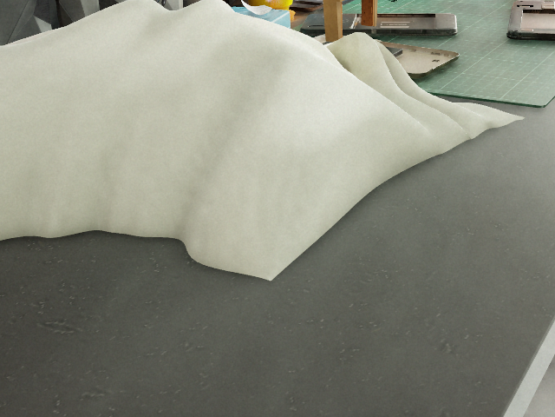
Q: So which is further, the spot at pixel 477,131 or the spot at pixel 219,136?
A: The spot at pixel 477,131.
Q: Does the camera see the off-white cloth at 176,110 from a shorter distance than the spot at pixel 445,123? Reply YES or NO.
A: YES.
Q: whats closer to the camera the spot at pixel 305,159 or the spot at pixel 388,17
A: The spot at pixel 305,159.
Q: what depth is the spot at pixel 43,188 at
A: About 49.5 centimeters.
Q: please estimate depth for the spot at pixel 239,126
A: About 48.9 centimeters.
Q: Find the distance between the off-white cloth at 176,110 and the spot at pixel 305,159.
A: About 8.1 centimeters.
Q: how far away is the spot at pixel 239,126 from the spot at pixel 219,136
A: About 1.5 centimeters.
